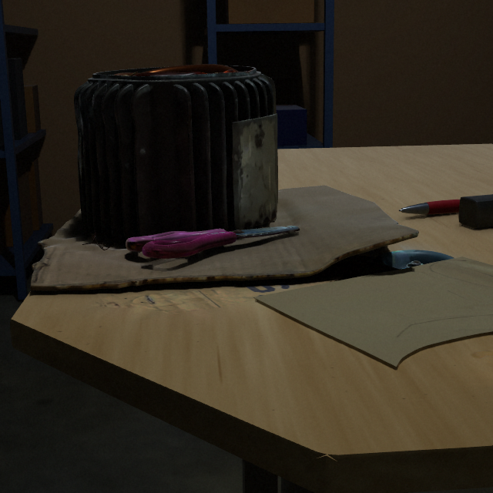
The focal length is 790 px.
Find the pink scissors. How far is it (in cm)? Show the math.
Position in the image: (162, 243)
Endpoints: (127, 249), (280, 234)
Size in pixels = √((280 - 127)² + (249 - 234)²) = 154 px
True size ≈ 11.5 cm
Distance from the camera = focal length · true size / size in pixels = 790 · 11.5 / 154 = 59.0 cm
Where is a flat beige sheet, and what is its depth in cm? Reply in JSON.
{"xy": [385, 305], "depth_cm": 46.2}
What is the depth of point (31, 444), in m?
1.842
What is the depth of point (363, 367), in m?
0.378
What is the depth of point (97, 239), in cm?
61.1
